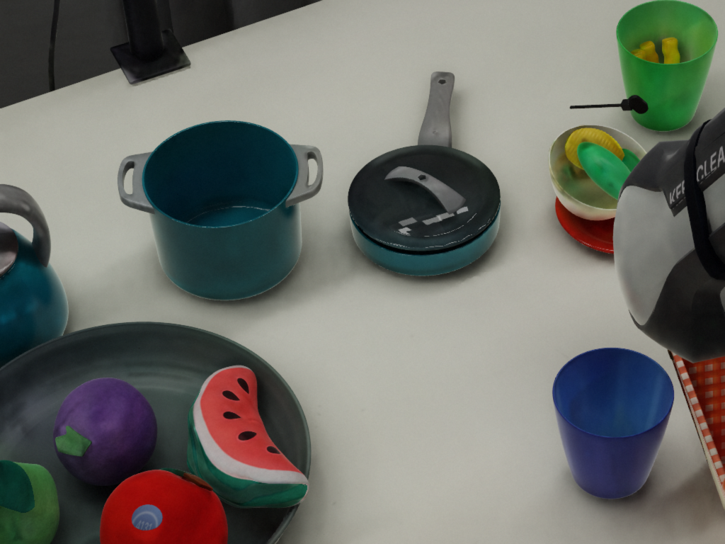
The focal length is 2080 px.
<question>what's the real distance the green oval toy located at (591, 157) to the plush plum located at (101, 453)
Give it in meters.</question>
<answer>0.42 meters</answer>
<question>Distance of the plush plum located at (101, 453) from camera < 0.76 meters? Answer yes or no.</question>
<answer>No</answer>
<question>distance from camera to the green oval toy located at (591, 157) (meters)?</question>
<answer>1.52 meters</answer>
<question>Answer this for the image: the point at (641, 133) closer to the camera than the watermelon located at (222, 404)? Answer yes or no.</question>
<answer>No</answer>
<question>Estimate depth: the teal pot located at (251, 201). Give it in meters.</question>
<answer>1.59 meters</answer>
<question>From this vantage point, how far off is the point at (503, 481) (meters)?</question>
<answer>1.39 meters</answer>
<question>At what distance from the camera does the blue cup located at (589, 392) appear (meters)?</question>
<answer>1.38 meters</answer>
